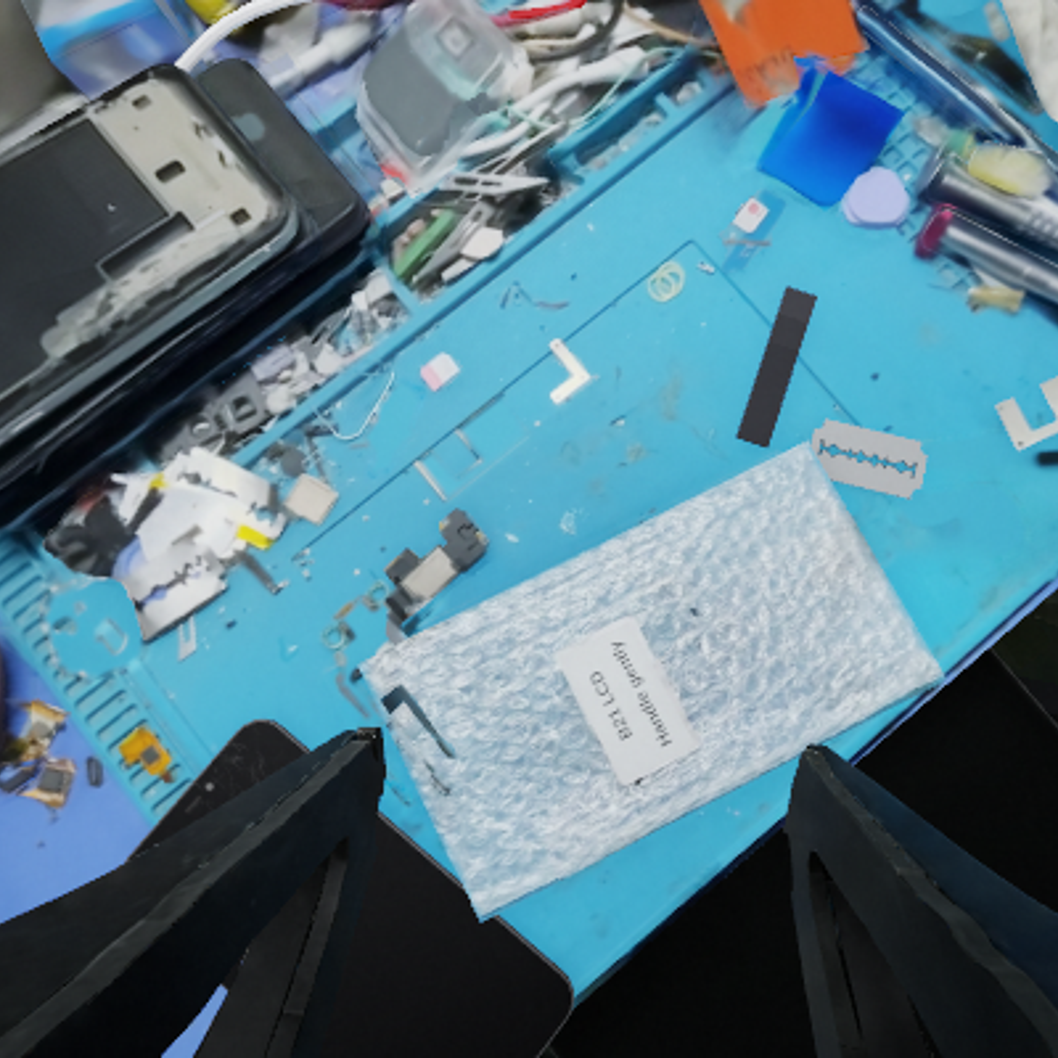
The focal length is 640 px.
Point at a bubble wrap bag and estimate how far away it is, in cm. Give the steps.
Location: (607, 686)
Opposite edges: (417, 793), (878, 563)
Apparent size = √((878 - 417)² + (793 - 563)²) = 515 px
Physical size ≈ 17.4 cm
Depth = focal length × physical size / apparent size = 640 × 17.4 / 515 = 21.6 cm
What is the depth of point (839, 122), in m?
0.236
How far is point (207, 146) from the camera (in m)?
0.200
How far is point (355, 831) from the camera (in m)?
0.083
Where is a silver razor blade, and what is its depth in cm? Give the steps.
Location: (858, 440)
Opposite edges: (809, 444), (925, 472)
Apparent size = √((925 - 809)² + (472 - 444)²) = 119 px
Physical size ≈ 4.2 cm
Depth = focal length × physical size / apparent size = 640 × 4.2 / 119 = 22.6 cm
